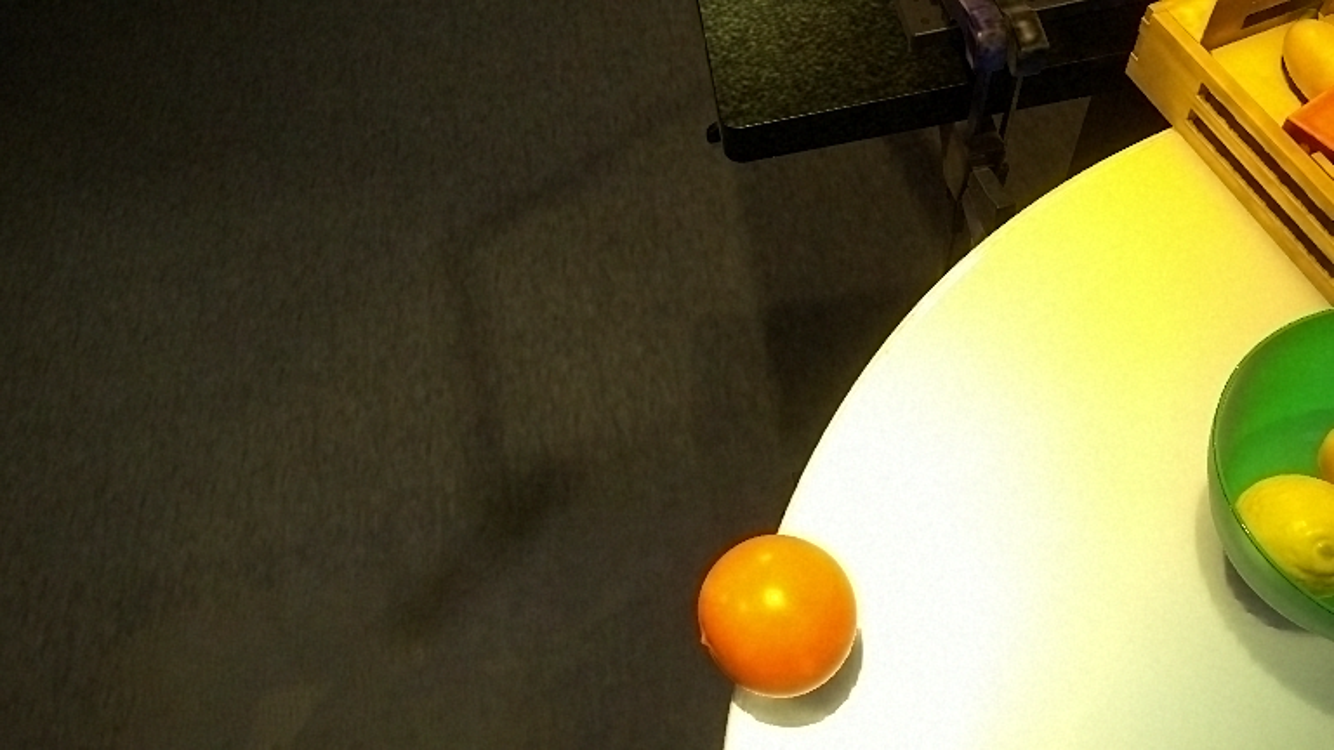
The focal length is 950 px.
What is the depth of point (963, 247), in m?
1.835
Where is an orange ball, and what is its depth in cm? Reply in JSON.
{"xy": [785, 598], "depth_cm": 40.4}
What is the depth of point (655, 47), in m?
2.254
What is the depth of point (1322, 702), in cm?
41.4
